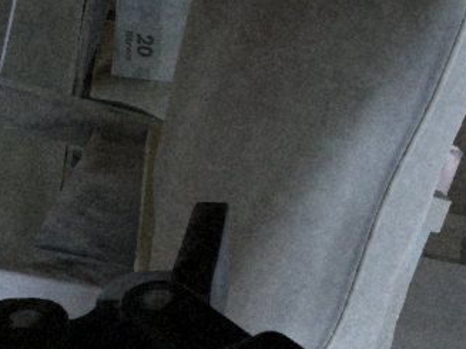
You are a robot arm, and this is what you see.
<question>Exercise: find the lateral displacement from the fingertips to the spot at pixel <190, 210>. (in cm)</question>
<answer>Left 6.4 centimetres.</answer>
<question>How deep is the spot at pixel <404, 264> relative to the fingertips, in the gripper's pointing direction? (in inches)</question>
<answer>3.6 inches.</answer>
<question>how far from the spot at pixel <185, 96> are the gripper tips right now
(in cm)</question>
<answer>19.7 centimetres.</answer>
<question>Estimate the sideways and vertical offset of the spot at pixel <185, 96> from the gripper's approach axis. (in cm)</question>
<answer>Left 7.8 centimetres and down 1.7 centimetres.</answer>
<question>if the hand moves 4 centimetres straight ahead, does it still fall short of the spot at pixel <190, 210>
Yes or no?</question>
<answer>Yes.</answer>
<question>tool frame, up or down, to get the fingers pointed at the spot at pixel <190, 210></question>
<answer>Down.</answer>
